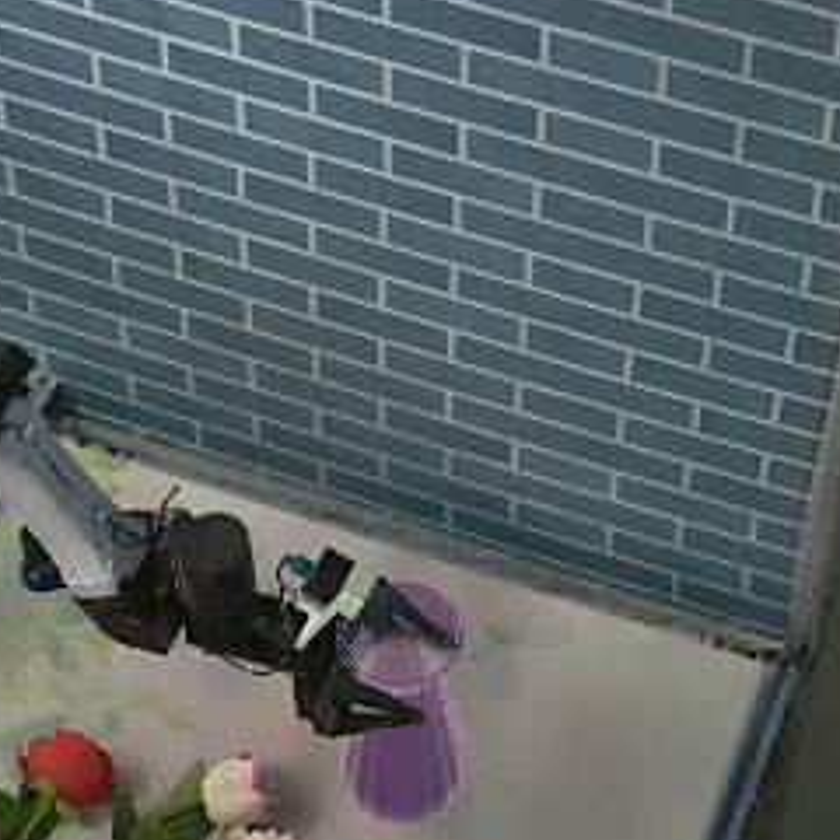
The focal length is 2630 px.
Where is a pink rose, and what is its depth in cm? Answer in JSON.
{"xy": [211, 792], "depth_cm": 217.4}
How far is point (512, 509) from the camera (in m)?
2.39
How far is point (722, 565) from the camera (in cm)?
235.3
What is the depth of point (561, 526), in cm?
238.9
